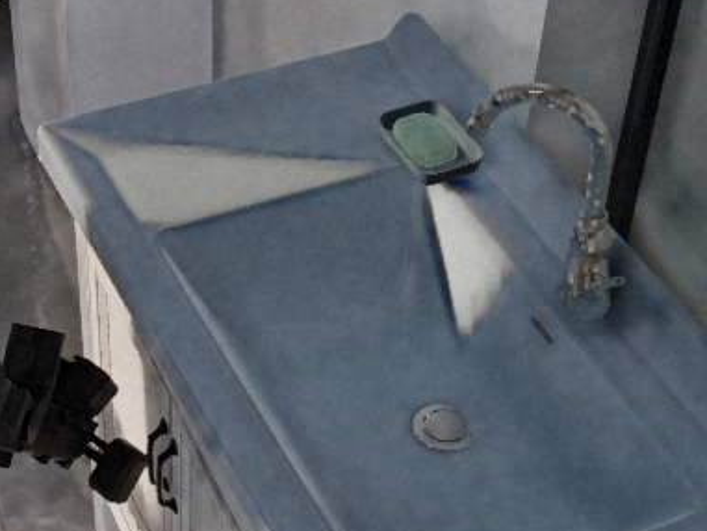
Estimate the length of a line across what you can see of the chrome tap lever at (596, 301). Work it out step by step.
True size ≈ 4.6 cm
Edge pixels: (596, 275), (596, 319)
Apparent size = 319 − 275 = 44 px
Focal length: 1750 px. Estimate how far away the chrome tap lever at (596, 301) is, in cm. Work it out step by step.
Depth = focal length × true size / apparent size = 1750 × 4.6 / 44 = 183.0 cm
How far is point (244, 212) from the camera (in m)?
2.009
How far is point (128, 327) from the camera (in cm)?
208.8
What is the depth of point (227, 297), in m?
2.021
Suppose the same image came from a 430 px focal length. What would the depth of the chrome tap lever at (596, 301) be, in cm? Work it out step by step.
Depth = focal length × true size / apparent size = 430 × 4.6 / 44 = 45.0 cm
